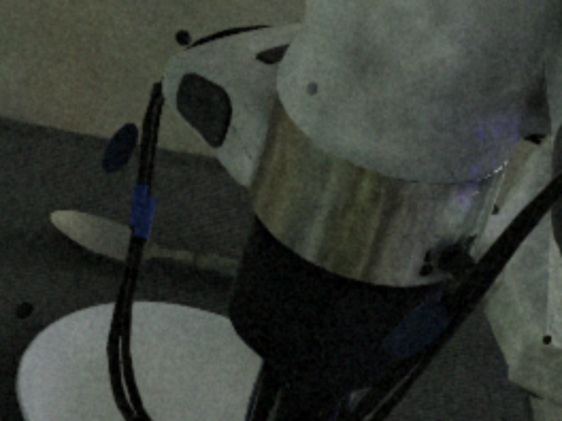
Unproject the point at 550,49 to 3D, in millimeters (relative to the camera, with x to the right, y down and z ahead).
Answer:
(91, -54, 1010)

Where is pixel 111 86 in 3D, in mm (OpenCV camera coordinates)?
(-85, -62, 1492)

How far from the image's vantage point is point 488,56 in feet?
3.252

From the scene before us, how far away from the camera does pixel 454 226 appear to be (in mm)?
1037

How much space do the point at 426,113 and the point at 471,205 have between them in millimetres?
46

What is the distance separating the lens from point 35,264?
1353 millimetres

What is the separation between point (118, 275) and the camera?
136.2 centimetres

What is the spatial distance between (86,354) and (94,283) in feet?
0.215

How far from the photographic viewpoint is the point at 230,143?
42.12 inches

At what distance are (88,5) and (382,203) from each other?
553 mm

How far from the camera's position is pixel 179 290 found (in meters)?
1.364

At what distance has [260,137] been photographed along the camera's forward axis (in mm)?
1048

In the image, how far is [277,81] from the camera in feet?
3.420

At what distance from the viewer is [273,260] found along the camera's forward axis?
1062 millimetres

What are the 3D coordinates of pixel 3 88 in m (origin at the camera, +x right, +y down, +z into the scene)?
(-0.137, -0.060, 1.468)
